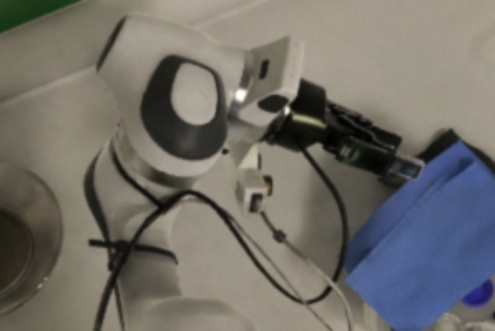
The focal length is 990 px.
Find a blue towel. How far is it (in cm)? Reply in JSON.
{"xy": [464, 240], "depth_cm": 108.5}
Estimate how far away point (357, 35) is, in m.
1.305
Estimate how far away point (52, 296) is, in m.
1.220
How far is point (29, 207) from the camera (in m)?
1.281
